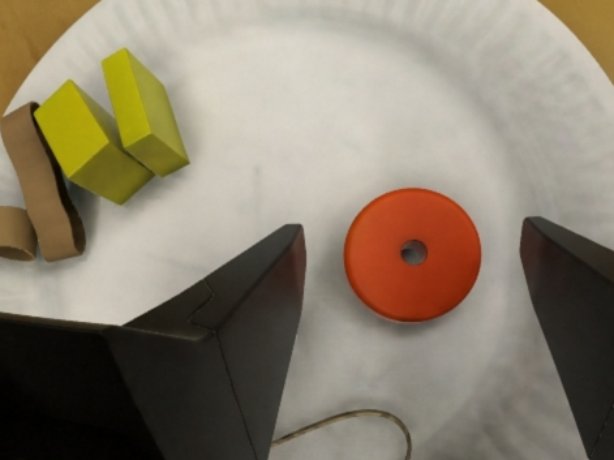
Which way should you move, and how far in each direction, so you point directly at the yellow block at <147, 112>? Answer in a sentence. Answer: Relative to where the gripper currently aims, the yellow block at <147, 112> lies 2.8 inches to the left and 1.1 inches up.
L/R offset to the wide rubber band at <39, 201> from the tips? Answer in a sentence. Answer: Measured left/right from the fingertips, the wide rubber band at <39, 201> sits 4.4 inches to the left.
What is the full left/right, up/down, forward/back move of the jaws toward the surface at <131, 14>? Answer in a sentence. Answer: From the current fingertip position, the surface at <131, 14> is reached by moving 3.7 inches to the left, 2.1 inches up and 2.4 inches forward.
What is the Euclidean distance from the gripper fingertips to the small orange toy? Reply in plain English. Answer: Distance from the fingertips to the small orange toy: 0.6 inches.
